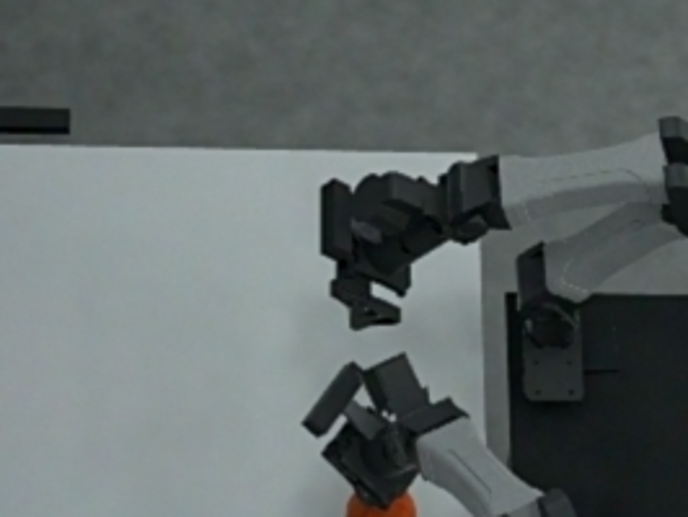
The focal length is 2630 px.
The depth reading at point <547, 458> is 3.13 metres.
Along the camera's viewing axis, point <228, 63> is 4.37 metres out.
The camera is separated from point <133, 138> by 4.29 metres.
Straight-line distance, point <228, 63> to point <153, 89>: 0.13 metres.
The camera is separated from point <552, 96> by 4.36 metres.
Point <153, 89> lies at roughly 4.34 metres from the camera.
